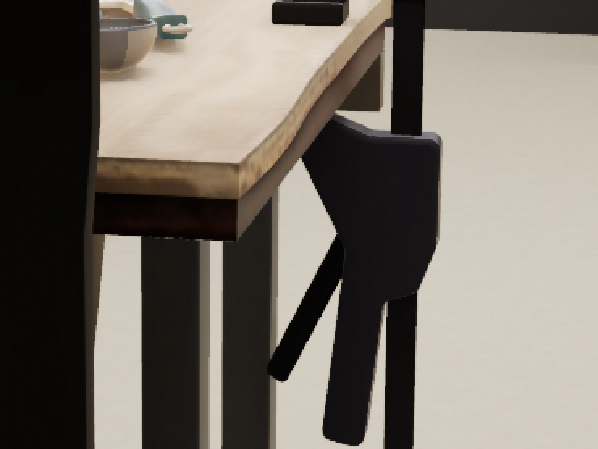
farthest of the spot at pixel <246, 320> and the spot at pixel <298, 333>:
The spot at pixel <246, 320>
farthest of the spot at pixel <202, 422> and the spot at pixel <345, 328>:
The spot at pixel <202, 422>
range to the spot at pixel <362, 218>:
99 centimetres
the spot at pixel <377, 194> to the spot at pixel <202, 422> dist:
35 centimetres
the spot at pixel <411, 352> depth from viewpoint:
101 centimetres
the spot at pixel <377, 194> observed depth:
99 centimetres
